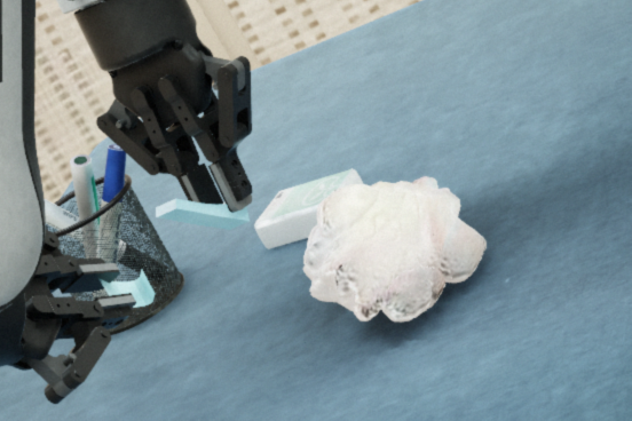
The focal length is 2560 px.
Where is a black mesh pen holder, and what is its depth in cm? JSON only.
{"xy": [142, 314], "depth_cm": 196.5}
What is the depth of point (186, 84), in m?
1.77
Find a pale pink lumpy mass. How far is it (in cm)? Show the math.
Pixel: (410, 223)
Edge pixels: (303, 261), (485, 241)
Apparent size = sqrt((485 - 303)^2 + (261 - 241)^2) = 183 px
Real size: about 12.4 cm
Depth = focal length * real size / apparent size = 2560 * 12.4 / 183 = 173.5 cm
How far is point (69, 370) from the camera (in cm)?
150.1
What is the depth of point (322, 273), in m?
1.70
